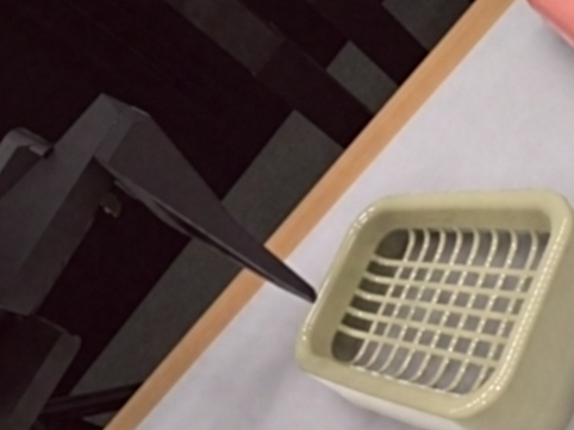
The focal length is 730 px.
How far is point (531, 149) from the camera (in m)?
0.314
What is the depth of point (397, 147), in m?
0.397
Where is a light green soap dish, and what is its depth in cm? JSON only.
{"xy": [548, 331], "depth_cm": 22.6}
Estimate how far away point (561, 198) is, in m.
0.238
